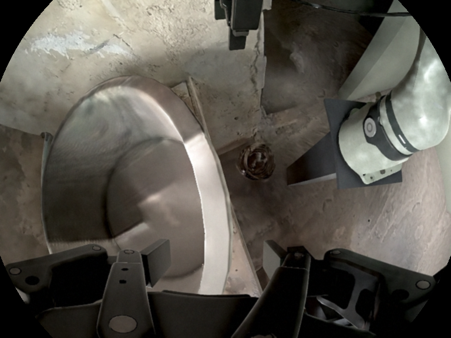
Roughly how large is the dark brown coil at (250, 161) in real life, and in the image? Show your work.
True size ≈ 24.5 cm
Edge pixels: (237, 161), (275, 161)
Size in the image = 275 − 237 = 38 px
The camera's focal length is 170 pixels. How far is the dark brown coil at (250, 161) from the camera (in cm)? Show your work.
Distance from the camera = focal length × true size ÷ size in the image = 170 × 24.5 ÷ 38 = 109.6 cm
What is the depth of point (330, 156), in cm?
44.7
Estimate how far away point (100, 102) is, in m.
0.237
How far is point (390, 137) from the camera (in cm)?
16.3
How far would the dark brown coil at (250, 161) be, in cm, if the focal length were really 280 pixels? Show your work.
Distance from the camera = focal length × true size ÷ size in the image = 280 × 24.5 ÷ 38 = 180.5 cm
